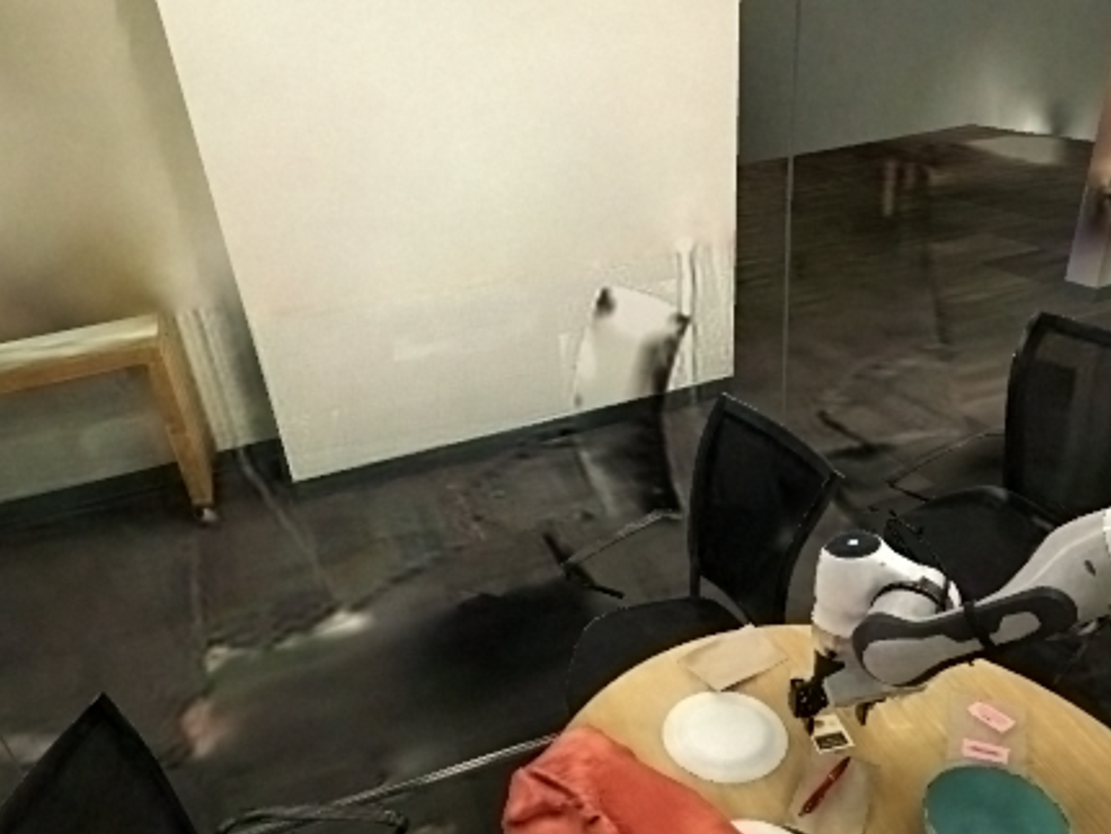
The estimated width of the white plate near (698, 742) is 19 centimetres.
Between the beige paper near (711, 662) and the white plate near (698, 742), the distance is 19 centimetres.
The beige paper near (711, 662) sits 150 centimetres from the camera.
